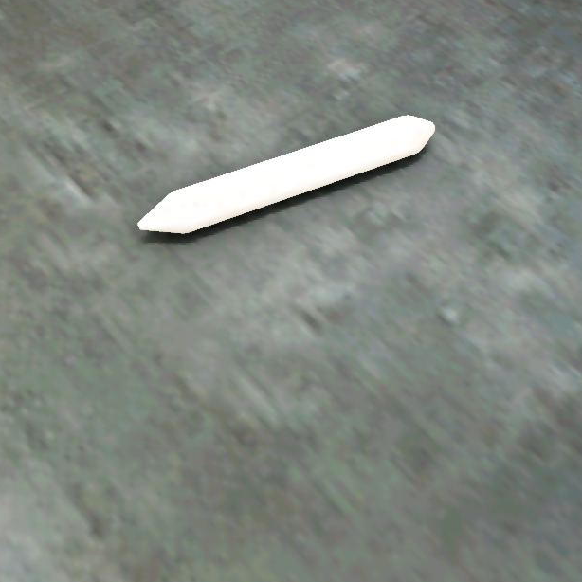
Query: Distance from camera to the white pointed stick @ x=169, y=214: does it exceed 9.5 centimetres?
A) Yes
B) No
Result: A
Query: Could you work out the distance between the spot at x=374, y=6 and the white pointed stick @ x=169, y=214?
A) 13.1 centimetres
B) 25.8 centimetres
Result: A
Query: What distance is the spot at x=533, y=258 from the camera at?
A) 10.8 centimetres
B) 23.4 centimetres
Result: B
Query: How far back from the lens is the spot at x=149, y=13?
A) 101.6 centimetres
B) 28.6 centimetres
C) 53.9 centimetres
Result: B
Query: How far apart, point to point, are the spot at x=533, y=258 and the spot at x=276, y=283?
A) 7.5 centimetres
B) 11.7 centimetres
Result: A
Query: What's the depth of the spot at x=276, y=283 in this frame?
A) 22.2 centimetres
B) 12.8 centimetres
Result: A
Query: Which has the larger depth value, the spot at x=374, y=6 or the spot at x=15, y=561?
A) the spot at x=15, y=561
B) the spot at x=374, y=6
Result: B
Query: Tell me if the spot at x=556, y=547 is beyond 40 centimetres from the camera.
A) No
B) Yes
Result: A
